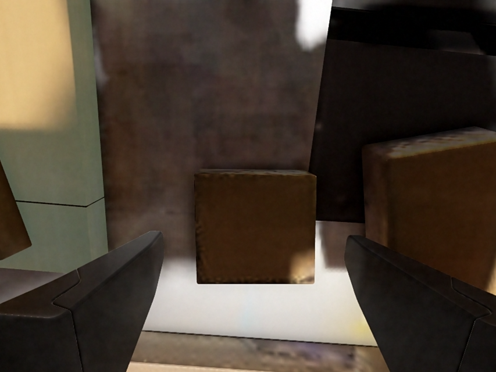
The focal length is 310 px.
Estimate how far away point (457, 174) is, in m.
0.105
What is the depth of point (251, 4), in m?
0.106
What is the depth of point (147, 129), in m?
0.120
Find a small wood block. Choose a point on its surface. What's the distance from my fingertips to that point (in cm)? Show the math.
Where the fingertips would meet: at (254, 247), depth ≈ 10.9 cm
Small wood block: at (270, 234), depth ≈ 11.5 cm
Ahead = object depth − fingertip depth = 11.5 − 10.9 = 0.6 cm
Right of the fingertips ≈ 0.6 cm
Down from the fingertips ≈ -0.3 cm
Total distance = √(ahead² + right² + down²) = √(0.6² + 0.6² + (-0.3)²) = 0.9 cm
